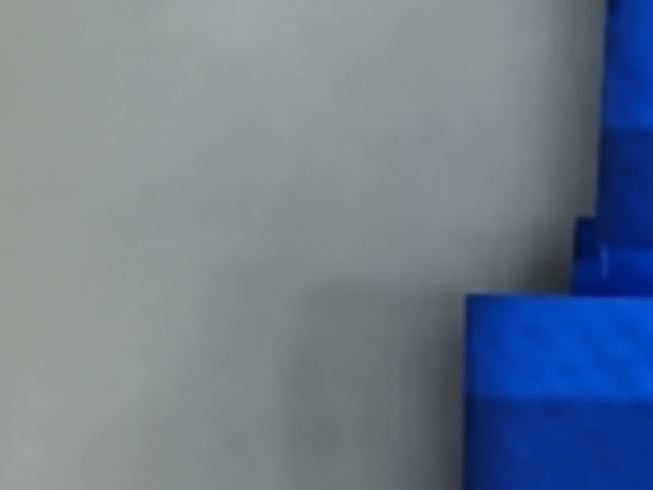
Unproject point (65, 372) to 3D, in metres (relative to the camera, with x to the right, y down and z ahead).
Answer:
(-0.024, 0.011, 0.197)

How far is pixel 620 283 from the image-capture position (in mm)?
185

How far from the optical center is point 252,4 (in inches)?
7.51

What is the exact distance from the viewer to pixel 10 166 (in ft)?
0.639

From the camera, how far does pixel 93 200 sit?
0.194 metres

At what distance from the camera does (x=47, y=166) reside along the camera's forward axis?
0.195m

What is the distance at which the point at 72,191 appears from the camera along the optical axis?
7.66 inches

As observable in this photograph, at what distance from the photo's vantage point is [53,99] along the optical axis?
0.636ft

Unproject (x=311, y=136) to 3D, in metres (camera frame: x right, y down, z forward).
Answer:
(-0.001, -0.010, 0.192)

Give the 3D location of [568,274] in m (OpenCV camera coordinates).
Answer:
(0.022, 0.003, 0.191)

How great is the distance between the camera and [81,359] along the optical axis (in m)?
0.196

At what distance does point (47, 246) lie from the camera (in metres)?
0.195
